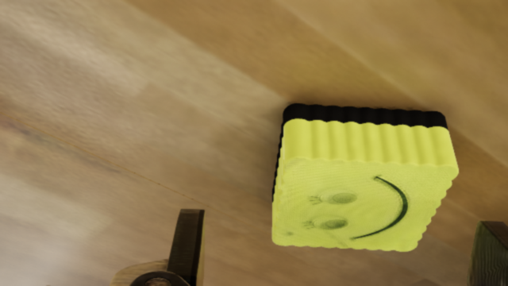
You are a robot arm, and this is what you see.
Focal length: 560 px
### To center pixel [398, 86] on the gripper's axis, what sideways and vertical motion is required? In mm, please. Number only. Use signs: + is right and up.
+19, +43

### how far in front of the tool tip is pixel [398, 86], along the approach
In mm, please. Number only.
8

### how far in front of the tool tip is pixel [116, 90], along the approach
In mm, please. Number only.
13

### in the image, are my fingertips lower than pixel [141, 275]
no

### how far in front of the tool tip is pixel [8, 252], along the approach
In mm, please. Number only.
72

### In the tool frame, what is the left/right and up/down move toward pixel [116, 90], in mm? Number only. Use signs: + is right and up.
-66, +41

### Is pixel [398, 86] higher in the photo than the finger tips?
yes

